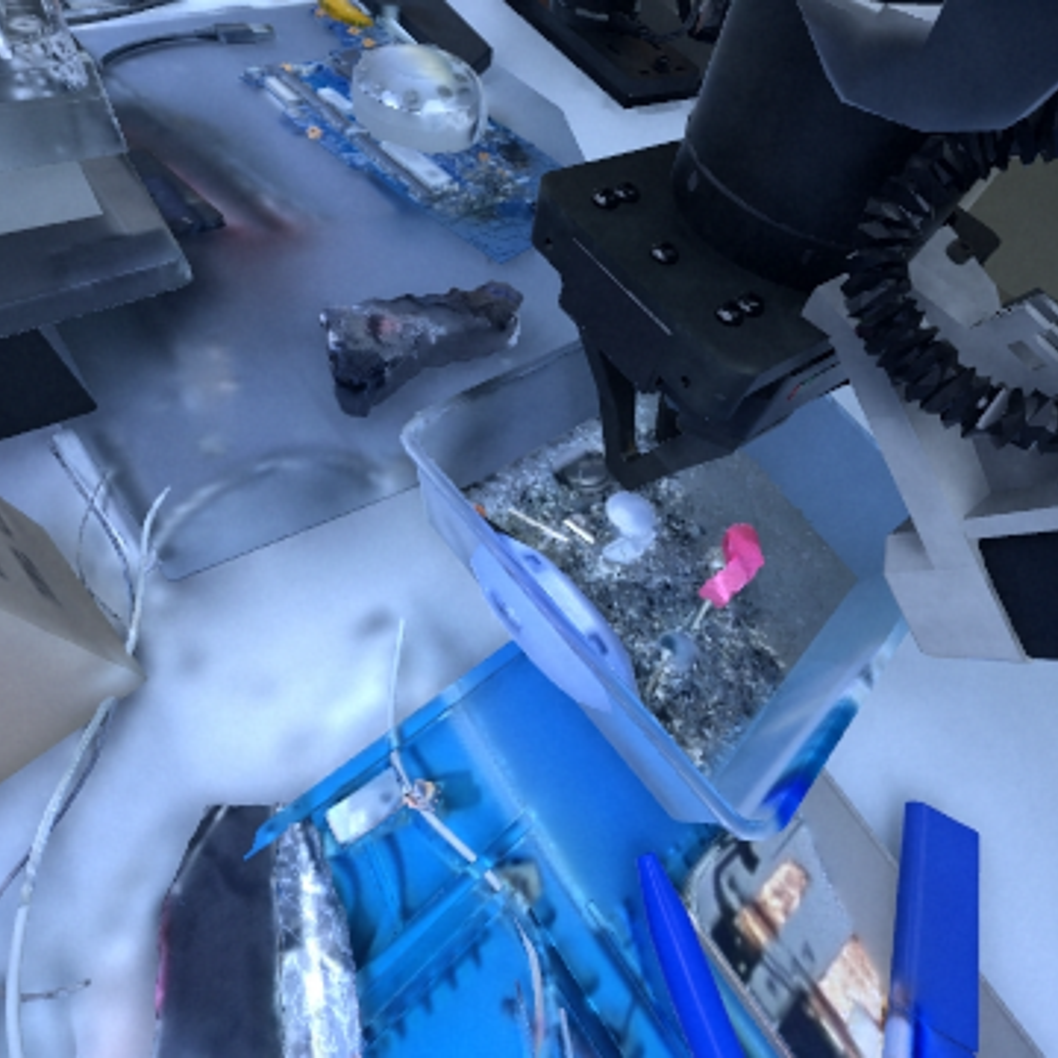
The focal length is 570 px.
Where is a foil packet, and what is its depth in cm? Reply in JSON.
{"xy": [248, 915], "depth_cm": 15.5}
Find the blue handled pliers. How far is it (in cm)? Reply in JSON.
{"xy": [933, 983], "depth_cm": 16.4}
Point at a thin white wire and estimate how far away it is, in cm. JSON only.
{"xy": [13, 1012], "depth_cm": 12.9}
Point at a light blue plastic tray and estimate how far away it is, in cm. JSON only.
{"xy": [812, 448], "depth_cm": 23.6}
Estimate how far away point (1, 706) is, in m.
0.148
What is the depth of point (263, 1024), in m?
0.143
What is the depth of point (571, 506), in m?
0.234
